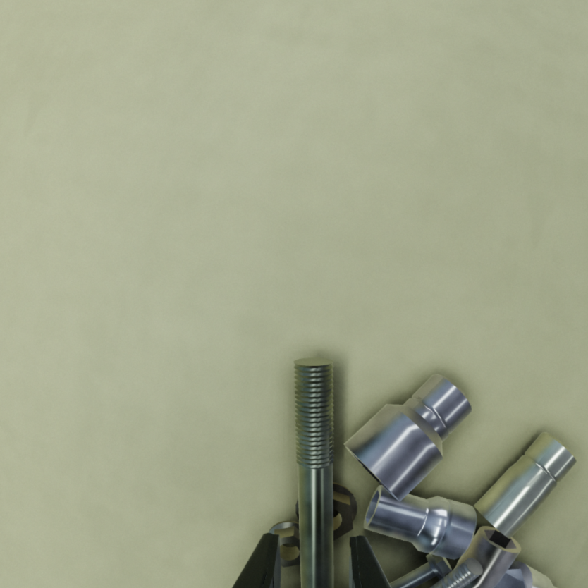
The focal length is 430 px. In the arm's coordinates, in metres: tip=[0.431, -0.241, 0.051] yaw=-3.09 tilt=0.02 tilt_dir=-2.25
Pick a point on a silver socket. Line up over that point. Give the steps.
Silver socket: pixel (410, 516)
Going straight down, the gripper lands at: (316, 568)
Error right in the image ~ 0.021 m
Error up in the image ~ 0.012 m
Image right, in the arm's axes = (cos(yaw), sin(yaw)) = (cos(-3.09), sin(-3.09)) = (-0.999, -0.052)
Image up, in the arm's axes = (-sin(yaw), cos(yaw)) = (0.052, -0.999)
Move = error right * image right + error up * image up = 0.021 * (-0.999, -0.052) + 0.012 * (0.052, -0.999) = (-0.020, -0.013) m
New position = tip + move = (0.431, -0.241) + (-0.020, -0.013) = (0.411, -0.254) m
Distance to move = sqrt((-0.020)**2 + (-0.013)**2) = 0.024 m
Lined up before moving (within 0.02 m)? 0.024 >= 0.02, so no
